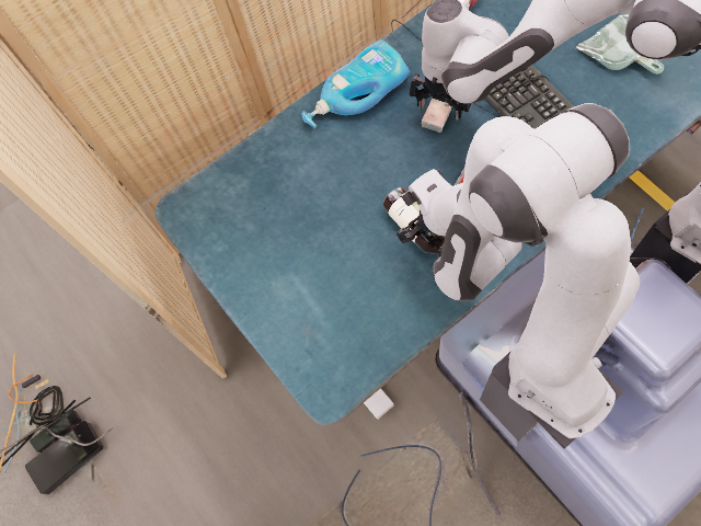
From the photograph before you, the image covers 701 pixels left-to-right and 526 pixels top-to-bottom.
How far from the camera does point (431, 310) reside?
1.485 meters

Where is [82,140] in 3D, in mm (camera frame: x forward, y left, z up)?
(1774, 705, 322)

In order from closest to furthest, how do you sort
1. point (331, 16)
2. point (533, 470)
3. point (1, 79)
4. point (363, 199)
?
point (1, 79), point (363, 199), point (533, 470), point (331, 16)

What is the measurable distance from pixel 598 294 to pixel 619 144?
203 millimetres

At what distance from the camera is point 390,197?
5.028ft

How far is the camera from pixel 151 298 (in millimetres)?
1722

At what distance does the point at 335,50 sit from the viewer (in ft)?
7.038

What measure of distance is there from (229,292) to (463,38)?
2.458 ft

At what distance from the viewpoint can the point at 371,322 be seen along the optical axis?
1486mm

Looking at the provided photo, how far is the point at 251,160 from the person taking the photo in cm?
167.9

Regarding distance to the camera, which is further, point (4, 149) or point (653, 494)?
point (653, 494)

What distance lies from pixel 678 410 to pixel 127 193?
1.645 metres

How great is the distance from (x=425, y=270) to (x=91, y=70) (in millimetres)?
943

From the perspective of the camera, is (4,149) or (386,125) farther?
(386,125)

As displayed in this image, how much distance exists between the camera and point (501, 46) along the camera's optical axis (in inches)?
48.98

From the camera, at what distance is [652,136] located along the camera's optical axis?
5.267 feet

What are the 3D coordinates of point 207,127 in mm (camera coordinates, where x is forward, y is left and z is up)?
(2021, 429, 406)

